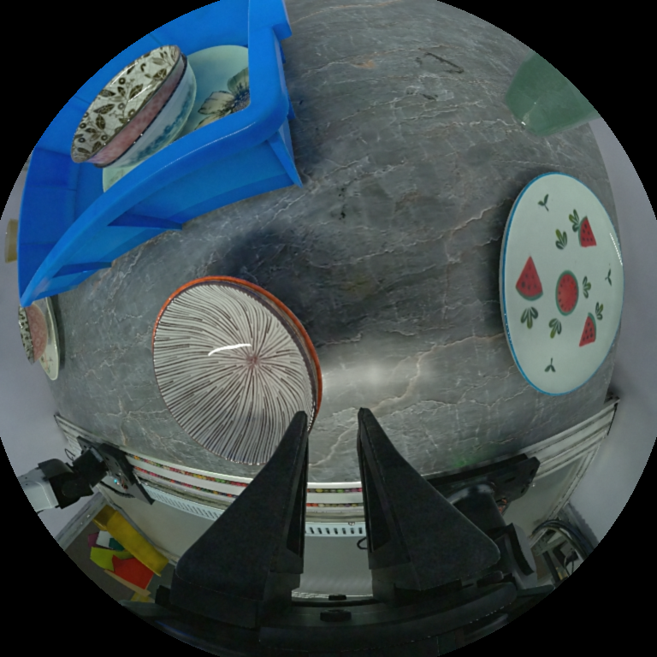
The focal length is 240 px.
Prompt: What's the length of the vector from the white plate @ x=580, y=306 to the striped bowl @ x=239, y=405? Round it. Reply in plain English.
Response: That's roughly 32 centimeters.

Prompt: Quick one: depth of the white plate @ x=580, y=306? Round it. Reply in plain English.
Response: Its depth is about 14 centimeters.

Prompt: Depth reading at the surface at x=406, y=353? Round it. Reply in plain English.
Response: It's 17 centimeters away.

Prompt: How far does the surface at x=406, y=353 sit from the surface at x=554, y=295? Round it. Reply in plain English.
Response: Straight line: 15 centimeters.

Prompt: Please estimate how far the surface at x=409, y=382 lies from the surface at x=354, y=247. Round it. Reply in plain English.
Response: Best guess: 11 centimeters.

